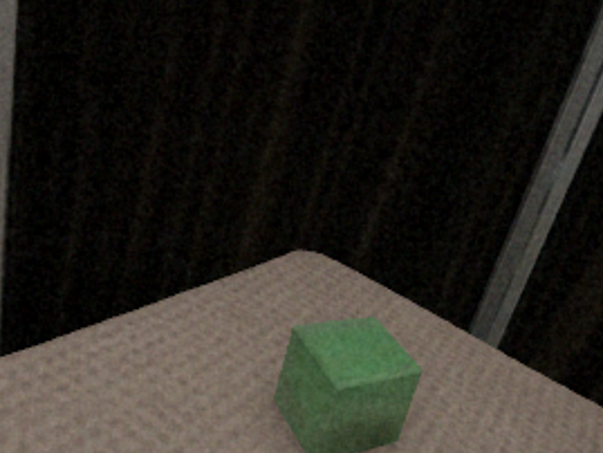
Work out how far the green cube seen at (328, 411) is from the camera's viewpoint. 273 millimetres
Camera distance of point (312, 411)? 286 millimetres
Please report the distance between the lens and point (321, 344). 296 millimetres
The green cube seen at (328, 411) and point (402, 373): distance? 42 millimetres
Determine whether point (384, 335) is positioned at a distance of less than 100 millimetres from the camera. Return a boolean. false
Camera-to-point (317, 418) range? 282 millimetres
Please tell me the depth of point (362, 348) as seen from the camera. 298 millimetres
